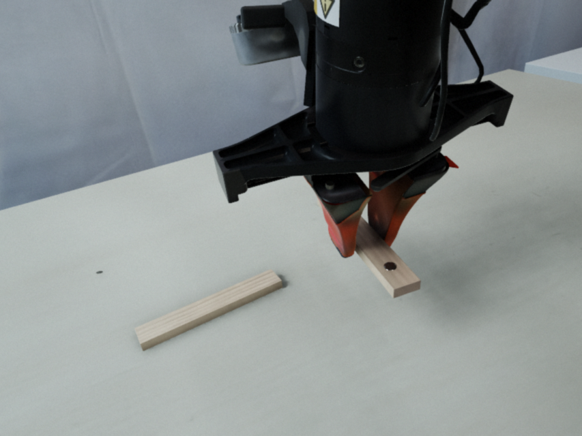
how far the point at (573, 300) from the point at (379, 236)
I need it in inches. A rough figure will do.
6
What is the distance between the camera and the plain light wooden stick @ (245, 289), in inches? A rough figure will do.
13
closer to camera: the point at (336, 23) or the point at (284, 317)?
point at (336, 23)
